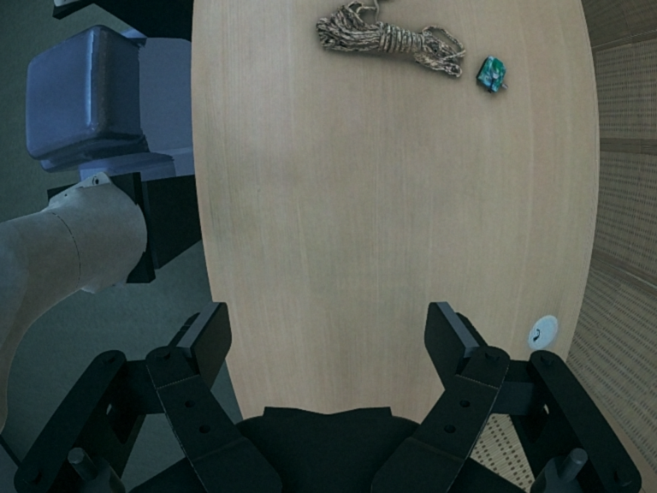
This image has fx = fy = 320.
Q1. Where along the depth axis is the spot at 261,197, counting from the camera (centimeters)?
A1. 42.6 centimeters

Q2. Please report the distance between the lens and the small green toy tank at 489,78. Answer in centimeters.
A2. 36.7 centimeters

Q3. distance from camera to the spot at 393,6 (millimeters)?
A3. 357 millimeters

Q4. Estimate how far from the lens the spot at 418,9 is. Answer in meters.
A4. 0.358 meters

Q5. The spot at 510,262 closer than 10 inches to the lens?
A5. no

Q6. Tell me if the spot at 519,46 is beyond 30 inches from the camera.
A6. no

